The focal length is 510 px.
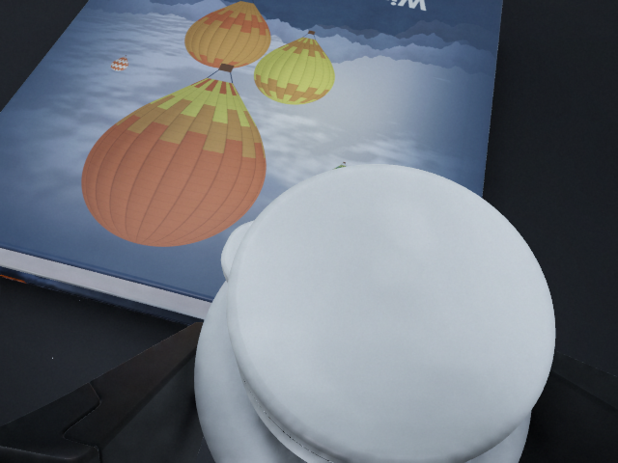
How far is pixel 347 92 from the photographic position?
0.770 ft

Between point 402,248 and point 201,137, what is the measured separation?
0.169 m

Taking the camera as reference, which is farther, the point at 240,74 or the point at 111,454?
the point at 240,74

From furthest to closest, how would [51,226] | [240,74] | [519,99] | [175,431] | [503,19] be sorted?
[503,19] > [519,99] > [240,74] > [51,226] > [175,431]

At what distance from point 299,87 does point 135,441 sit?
19.5 cm

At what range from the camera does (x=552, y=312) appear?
0.061 metres

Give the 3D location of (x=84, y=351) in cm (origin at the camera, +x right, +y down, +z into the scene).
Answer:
(-9.3, 5.0, 21.4)

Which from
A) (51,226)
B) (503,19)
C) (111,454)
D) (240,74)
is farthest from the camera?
(503,19)

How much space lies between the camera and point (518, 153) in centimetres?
27.8

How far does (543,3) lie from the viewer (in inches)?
13.67

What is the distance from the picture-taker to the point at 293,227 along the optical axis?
0.065m

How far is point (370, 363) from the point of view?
57mm

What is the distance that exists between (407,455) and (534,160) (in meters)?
0.257

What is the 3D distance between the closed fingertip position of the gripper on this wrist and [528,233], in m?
0.176

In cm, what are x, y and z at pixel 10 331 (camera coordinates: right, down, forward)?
(-12.6, 4.2, 21.7)

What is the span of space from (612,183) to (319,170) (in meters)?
0.166

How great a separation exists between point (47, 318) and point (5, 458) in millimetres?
202

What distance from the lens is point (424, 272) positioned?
0.206 ft

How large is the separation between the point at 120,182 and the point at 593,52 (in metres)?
0.295

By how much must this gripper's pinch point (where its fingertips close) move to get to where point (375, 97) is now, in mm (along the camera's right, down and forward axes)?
(23, -86, 124)

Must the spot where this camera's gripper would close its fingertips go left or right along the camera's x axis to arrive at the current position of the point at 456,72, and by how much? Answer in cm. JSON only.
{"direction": "right", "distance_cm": 6.3}

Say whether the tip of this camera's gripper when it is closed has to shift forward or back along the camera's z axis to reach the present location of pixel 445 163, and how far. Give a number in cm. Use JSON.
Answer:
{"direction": "forward", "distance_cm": 10.6}

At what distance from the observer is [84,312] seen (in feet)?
0.731

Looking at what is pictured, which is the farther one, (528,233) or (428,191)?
(528,233)

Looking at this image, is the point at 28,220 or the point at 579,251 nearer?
the point at 28,220

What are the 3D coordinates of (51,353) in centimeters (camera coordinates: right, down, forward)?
(-10.7, 5.1, 21.3)

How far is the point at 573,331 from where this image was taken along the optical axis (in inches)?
8.91
